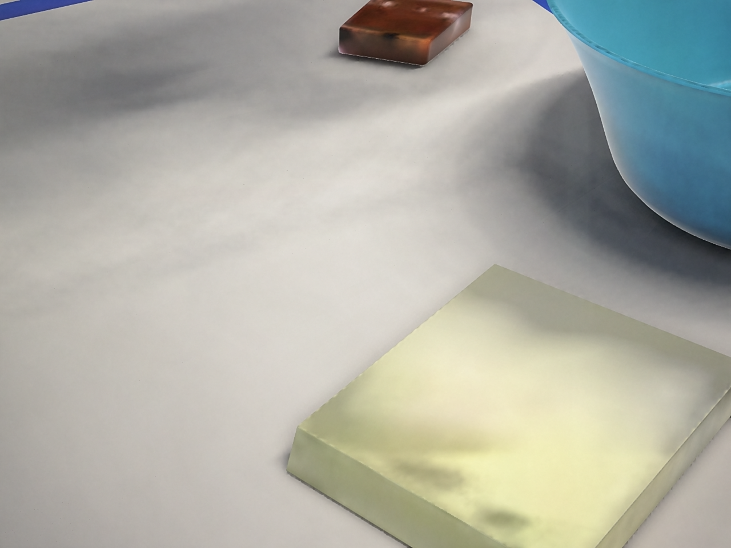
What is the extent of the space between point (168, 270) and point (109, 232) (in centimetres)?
3.6

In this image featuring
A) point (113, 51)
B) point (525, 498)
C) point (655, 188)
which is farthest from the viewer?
point (113, 51)

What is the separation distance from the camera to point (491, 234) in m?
0.363

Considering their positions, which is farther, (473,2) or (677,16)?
(473,2)

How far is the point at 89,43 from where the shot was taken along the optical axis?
1.733 ft

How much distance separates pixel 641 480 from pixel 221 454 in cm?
10.6

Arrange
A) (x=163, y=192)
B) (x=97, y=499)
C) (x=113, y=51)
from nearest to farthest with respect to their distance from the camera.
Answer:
(x=97, y=499) < (x=163, y=192) < (x=113, y=51)

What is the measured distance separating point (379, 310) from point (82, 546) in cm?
11.1

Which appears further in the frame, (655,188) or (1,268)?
(1,268)

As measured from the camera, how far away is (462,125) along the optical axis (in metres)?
0.426

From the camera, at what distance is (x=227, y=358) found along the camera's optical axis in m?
0.324

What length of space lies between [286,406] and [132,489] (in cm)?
4.6

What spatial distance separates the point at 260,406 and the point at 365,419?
37mm

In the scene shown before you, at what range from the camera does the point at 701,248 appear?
0.346m

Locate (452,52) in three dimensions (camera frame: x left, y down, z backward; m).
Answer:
(-0.037, -0.094, -0.481)

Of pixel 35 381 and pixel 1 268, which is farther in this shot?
pixel 1 268

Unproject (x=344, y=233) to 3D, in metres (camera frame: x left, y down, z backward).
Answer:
(0.007, -0.013, -0.372)

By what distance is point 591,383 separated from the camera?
28.4 centimetres

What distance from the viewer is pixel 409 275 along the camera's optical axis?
1.145 ft

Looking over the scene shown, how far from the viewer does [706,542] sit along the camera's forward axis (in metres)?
0.253

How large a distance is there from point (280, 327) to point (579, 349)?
89 millimetres

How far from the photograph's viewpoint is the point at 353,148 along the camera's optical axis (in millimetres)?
419

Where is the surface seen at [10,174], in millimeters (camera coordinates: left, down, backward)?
(134, -37, -428)
